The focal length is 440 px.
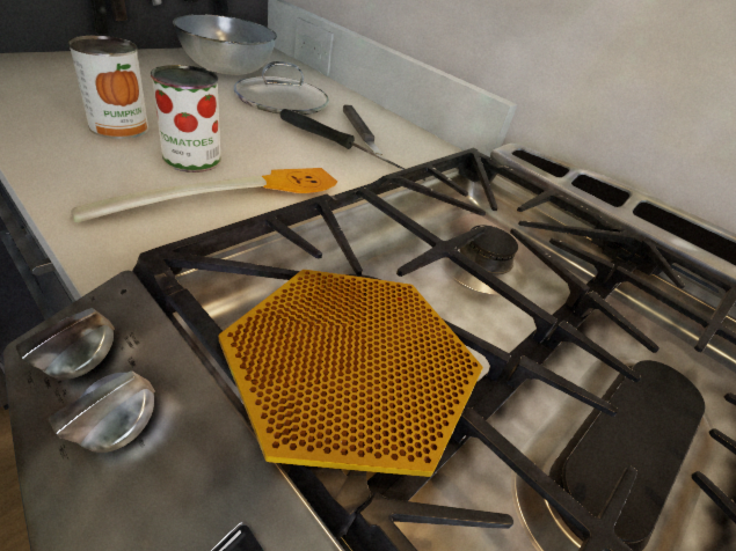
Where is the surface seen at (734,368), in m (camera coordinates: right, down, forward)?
(0.433, 0.110, 0.514)

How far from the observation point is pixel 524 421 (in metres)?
0.404

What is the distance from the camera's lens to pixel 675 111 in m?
0.561

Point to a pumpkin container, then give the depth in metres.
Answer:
[115,102], 0.571 metres

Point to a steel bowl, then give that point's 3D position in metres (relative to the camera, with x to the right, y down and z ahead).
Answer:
(226, 38), at (-0.306, -0.514, 0.944)

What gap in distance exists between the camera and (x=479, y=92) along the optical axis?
721mm

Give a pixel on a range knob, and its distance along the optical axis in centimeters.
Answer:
(111,409), 27.7 centimeters

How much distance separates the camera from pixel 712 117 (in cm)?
53.7

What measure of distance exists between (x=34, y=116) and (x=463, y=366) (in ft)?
2.200

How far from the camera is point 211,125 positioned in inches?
21.57

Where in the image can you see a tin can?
(195, 151)

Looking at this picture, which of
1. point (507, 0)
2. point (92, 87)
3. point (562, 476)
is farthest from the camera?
point (507, 0)

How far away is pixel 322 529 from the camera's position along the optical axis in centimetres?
24.5

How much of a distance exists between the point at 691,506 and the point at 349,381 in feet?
1.048

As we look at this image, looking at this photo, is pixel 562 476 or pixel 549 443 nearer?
pixel 562 476

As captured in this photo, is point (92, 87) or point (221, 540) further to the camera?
point (92, 87)

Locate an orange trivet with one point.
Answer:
(366,380)

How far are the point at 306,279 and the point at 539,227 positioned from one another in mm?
319

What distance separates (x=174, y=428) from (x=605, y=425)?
0.347m

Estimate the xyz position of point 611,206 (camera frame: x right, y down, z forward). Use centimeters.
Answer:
(32.9, -9.3, 58.7)

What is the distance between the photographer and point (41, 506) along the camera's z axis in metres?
0.266

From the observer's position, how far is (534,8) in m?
0.636
